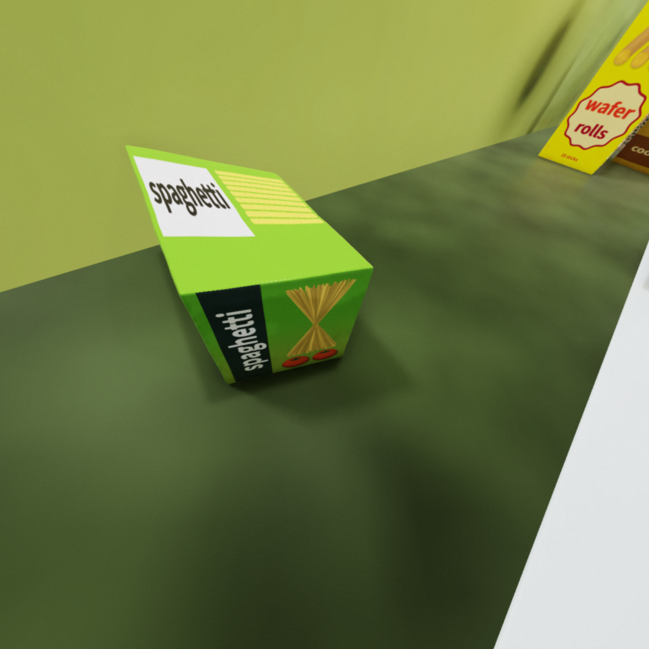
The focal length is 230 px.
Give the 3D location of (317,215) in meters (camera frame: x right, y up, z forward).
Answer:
(-0.003, 0.044, 0.094)

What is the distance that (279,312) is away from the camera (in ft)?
0.26

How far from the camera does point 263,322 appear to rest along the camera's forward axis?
3.21 inches

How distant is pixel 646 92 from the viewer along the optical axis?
31.8cm

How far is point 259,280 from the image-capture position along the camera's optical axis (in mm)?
68

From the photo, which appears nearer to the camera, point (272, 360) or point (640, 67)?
point (272, 360)

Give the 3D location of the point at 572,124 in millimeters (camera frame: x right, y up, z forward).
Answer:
(396, 321, 375)

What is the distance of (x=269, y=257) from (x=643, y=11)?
0.60 meters

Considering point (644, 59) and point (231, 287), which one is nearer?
point (231, 287)

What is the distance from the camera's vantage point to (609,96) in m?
0.34

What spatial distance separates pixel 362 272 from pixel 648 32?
0.58 metres

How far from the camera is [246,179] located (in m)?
0.11

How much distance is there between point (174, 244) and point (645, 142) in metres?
0.76

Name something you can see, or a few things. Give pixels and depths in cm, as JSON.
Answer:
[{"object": "low green box", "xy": [242, 227], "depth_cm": 8.3}, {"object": "tall yellow snack box", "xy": [599, 131], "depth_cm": 36.0}]

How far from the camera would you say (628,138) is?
0.53 m

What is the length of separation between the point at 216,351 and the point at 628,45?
0.63 m

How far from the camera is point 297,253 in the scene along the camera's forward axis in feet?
0.26

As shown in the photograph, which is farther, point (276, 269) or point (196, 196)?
point (196, 196)
